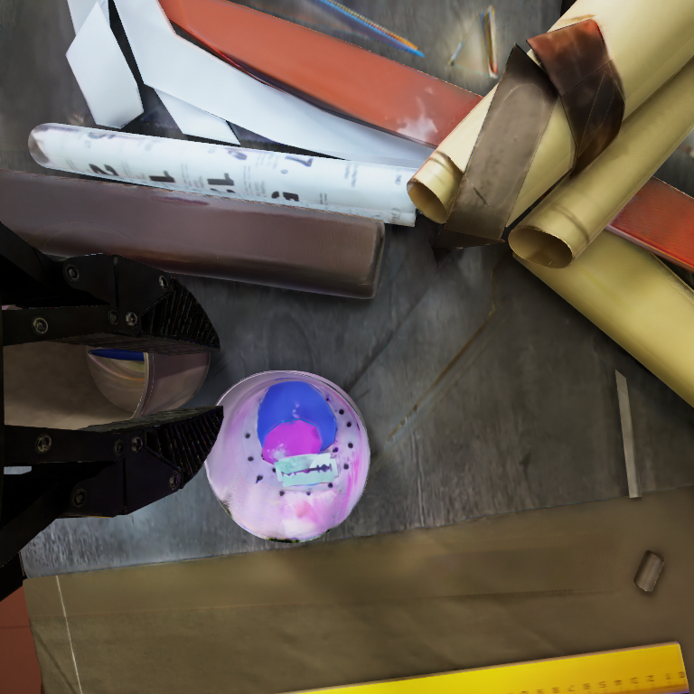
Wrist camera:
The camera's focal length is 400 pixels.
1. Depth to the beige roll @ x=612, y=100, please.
171 mm
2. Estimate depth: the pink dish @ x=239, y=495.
261 mm
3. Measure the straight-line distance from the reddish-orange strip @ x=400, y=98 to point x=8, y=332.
231 mm
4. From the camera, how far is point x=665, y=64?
170 mm
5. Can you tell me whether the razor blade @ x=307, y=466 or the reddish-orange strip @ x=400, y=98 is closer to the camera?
The reddish-orange strip
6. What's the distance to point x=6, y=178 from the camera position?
241 mm
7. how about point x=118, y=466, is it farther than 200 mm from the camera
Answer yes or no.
No
